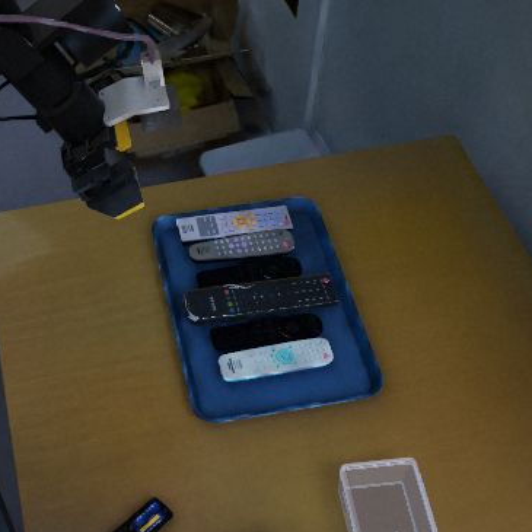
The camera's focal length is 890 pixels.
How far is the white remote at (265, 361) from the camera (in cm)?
121.6
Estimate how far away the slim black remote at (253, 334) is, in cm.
125.9
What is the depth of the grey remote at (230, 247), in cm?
131.8
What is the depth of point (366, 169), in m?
1.44
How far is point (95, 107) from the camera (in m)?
0.91
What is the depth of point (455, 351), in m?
1.24
